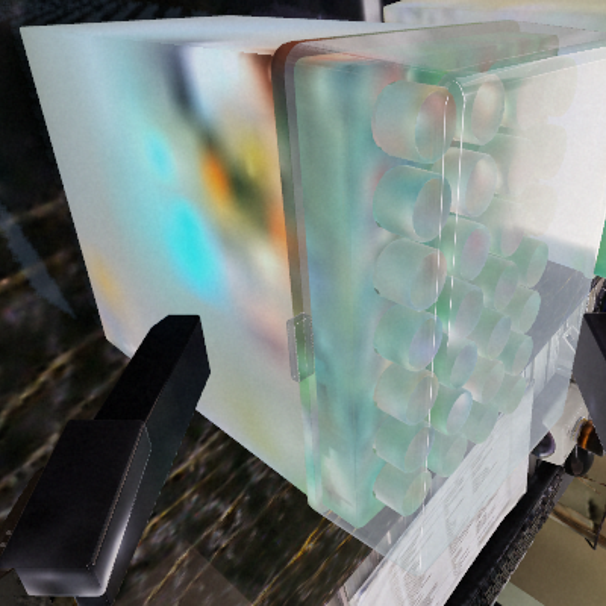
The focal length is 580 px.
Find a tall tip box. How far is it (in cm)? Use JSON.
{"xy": [385, 391], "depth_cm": 12.5}
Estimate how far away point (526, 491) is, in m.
0.787
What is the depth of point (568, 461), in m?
0.897
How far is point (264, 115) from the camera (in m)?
0.116
